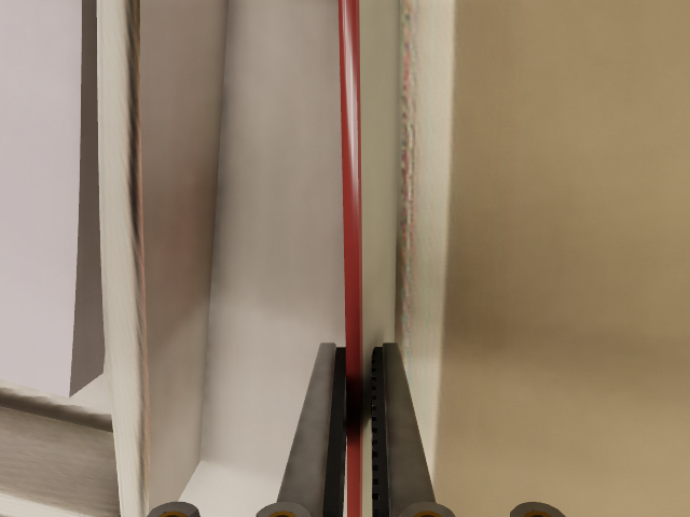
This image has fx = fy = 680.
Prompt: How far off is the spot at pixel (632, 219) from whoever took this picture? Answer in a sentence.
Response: The depth is 18.4 cm.

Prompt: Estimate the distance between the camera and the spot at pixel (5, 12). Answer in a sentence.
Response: I'd say 17.7 cm.

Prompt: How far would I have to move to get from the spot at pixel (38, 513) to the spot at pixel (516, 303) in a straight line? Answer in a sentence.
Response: I get 16.5 cm.

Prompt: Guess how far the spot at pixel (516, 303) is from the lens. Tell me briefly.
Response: 20.0 cm, roughly.

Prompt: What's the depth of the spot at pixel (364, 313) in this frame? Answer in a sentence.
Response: The camera is 17.0 cm from the spot at pixel (364, 313).

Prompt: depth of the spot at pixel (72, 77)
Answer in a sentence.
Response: The spot at pixel (72, 77) sits about 18.0 cm away.

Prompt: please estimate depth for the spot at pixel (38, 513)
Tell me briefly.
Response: 21.9 cm, roughly.

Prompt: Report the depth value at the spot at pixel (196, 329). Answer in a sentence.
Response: The depth is 22.2 cm.

